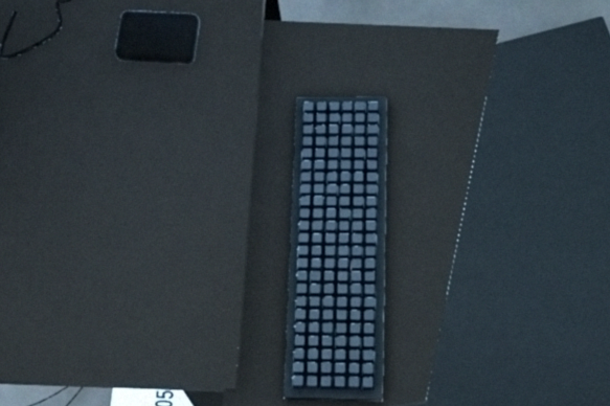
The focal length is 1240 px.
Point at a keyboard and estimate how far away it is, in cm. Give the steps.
Position in the image: (349, 334)
Edges: (333, 400), (339, 97)
Size in the image = √((339 − 333)² + (400 − 97)²) = 303 px
Real size ≈ 45.5 cm
Distance from the camera = focal length × real size ÷ size in the image = 1240 × 45.5 ÷ 303 = 186.2 cm
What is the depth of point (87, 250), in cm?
174.7
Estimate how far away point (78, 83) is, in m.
1.844
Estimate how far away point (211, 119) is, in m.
1.801
